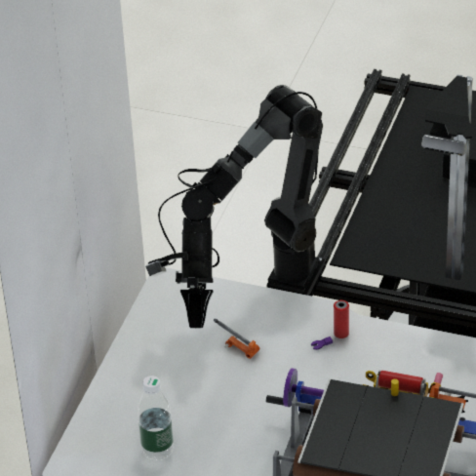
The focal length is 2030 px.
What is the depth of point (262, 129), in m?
3.767
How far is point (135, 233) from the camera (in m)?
4.263
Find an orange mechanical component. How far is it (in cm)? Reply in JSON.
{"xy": [230, 342], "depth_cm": 389.3}
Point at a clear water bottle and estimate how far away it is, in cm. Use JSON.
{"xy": [152, 426], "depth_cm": 362.3}
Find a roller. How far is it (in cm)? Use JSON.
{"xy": [339, 309], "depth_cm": 385.5}
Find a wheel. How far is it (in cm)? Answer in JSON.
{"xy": [290, 384], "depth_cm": 368.3}
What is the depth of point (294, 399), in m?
3.582
